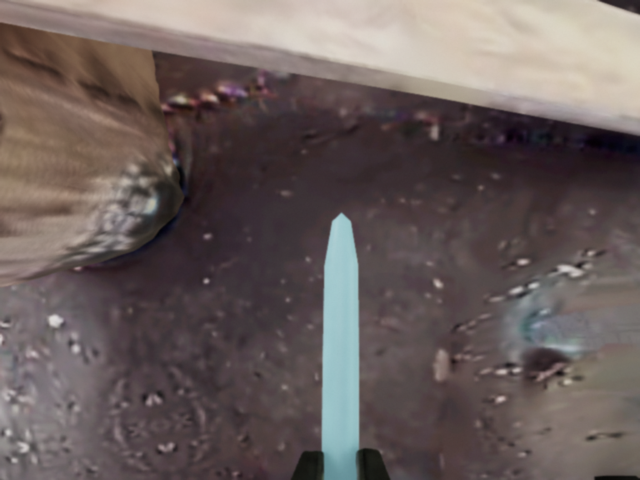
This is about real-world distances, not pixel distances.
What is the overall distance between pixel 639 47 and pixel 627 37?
0.43 inches

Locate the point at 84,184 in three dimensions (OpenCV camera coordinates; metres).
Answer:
(-0.121, -0.028, 0.204)

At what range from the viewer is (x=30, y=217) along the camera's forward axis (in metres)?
0.172

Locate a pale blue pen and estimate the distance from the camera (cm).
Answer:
(336,464), 8.7 cm

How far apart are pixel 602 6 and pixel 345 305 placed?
0.259 metres

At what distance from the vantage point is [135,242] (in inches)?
13.44

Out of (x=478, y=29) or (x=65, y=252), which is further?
(x=65, y=252)

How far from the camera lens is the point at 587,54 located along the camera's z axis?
0.221m

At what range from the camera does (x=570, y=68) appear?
213 millimetres

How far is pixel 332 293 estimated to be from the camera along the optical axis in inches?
3.60

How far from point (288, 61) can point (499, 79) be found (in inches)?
4.14

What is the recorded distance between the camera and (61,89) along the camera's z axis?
19.0 cm

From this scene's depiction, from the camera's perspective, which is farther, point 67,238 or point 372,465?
point 67,238

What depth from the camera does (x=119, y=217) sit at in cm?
26.6

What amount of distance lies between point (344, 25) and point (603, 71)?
15.9 centimetres

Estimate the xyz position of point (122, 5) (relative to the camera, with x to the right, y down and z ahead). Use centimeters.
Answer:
(-6.9, -8.2, 13.9)

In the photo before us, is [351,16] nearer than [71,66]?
Yes

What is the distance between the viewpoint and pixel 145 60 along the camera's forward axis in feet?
1.181
